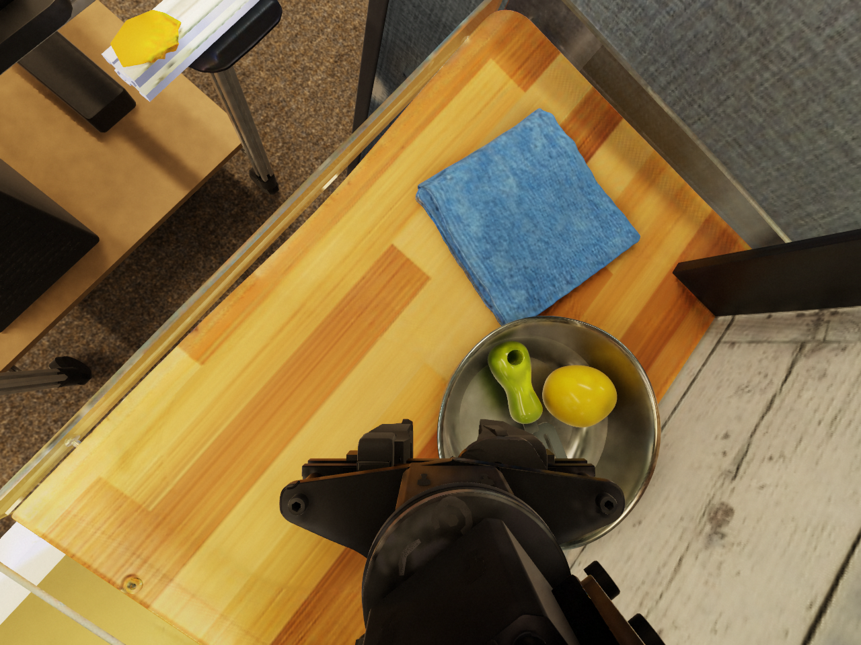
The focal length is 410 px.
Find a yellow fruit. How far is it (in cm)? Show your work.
Pixel: (573, 400)
Edges: (565, 423), (593, 367)
Apparent size = sqrt((593 - 565)^2 + (423 - 367)^2) = 63 px
Physical size ≈ 3.4 cm
Distance = focal length * physical size / apparent size = 410 * 3.4 / 63 = 22.1 cm
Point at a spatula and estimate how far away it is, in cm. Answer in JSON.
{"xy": [527, 398], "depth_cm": 22.0}
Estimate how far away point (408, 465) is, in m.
0.12
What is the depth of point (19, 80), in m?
0.51
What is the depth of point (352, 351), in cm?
22.9
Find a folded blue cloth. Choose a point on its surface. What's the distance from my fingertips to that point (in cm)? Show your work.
Where the fingertips would meet: at (446, 448), depth ≈ 18.6 cm
Folded blue cloth: at (522, 186), depth ≈ 25.1 cm
Forward = object depth - fingertip depth = 25.1 - 18.6 = 6.5 cm
Right of the fingertips ≈ 4.9 cm
Down from the fingertips ≈ -13.9 cm
Distance = sqrt(forward^2 + right^2 + down^2) = sqrt(6.5^2 + 4.9^2 + (-13.9)^2) = 16.1 cm
